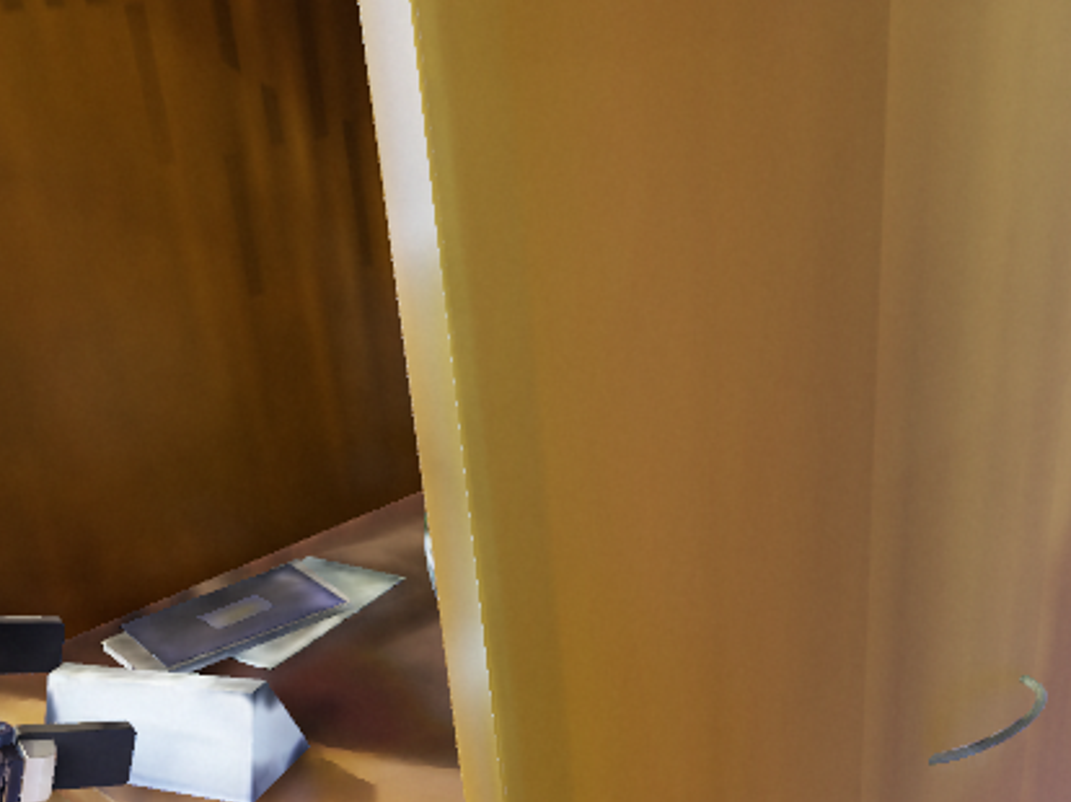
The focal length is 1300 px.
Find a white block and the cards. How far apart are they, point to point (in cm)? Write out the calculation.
White block: at (262, 741), depth ≈ 46.3 cm
Cards: at (275, 604), depth ≈ 58.3 cm
Gap in the image plane ≈ 5.7 cm
Depth gap = 58.3 - 46.3 = 12.0 cm
Total distance = √(gap in the image plane² + depth gap²) = √(5.7² + 12.0²) = 13.3 cm
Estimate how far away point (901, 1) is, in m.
0.323
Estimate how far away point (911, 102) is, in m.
0.339
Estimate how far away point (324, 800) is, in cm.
46.3
